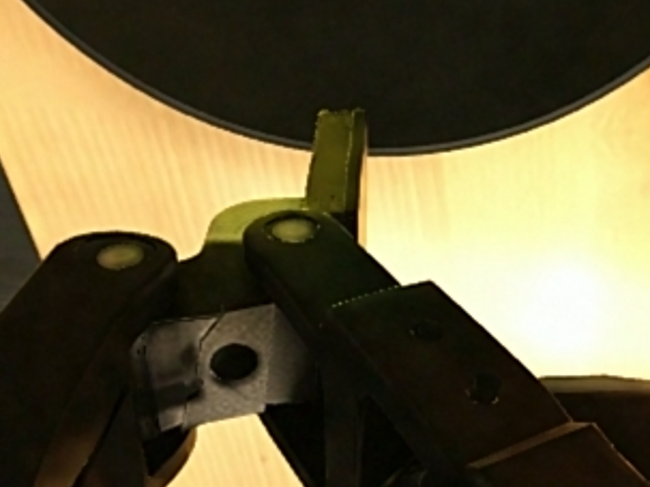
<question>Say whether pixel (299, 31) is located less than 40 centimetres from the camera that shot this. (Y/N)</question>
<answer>Y.</answer>
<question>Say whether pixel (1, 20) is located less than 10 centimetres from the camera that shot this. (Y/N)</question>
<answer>N.</answer>
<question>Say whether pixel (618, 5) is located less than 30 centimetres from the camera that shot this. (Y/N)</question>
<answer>Y.</answer>
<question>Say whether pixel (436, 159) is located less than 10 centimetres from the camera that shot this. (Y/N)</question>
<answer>N.</answer>
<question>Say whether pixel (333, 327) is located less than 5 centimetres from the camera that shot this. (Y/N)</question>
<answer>N.</answer>
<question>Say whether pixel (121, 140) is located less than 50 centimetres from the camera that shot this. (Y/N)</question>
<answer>Y.</answer>
